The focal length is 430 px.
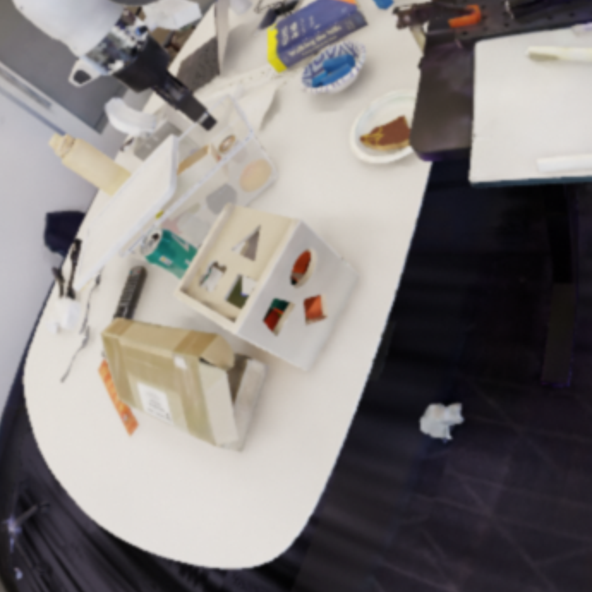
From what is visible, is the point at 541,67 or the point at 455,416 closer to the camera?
the point at 541,67

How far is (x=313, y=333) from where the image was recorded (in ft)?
1.69

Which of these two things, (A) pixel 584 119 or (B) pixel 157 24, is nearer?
(A) pixel 584 119

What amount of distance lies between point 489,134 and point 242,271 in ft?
0.97

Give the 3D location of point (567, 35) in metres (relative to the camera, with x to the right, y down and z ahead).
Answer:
(0.278, -0.256, 0.314)

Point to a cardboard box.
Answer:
(193,386)

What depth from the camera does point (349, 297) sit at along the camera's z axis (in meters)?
0.54

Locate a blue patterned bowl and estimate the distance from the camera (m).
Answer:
[308, 74], 0.777 m

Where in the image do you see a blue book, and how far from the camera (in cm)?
[309,31], 82.6 cm

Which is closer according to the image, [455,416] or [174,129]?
[174,129]

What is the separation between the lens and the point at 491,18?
14.77 inches

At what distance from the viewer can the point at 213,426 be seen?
19.60 inches

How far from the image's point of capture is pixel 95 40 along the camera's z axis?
0.39 meters

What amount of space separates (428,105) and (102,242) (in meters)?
0.66

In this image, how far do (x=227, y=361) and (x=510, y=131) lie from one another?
1.243 ft

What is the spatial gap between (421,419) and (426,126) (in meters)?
0.95

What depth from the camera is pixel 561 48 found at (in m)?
0.30

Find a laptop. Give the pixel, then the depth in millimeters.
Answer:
[191, 69], 1247 millimeters

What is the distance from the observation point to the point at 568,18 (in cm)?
31.2

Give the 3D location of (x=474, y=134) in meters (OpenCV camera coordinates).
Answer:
(0.160, -0.141, 0.340)

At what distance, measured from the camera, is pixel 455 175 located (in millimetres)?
1420
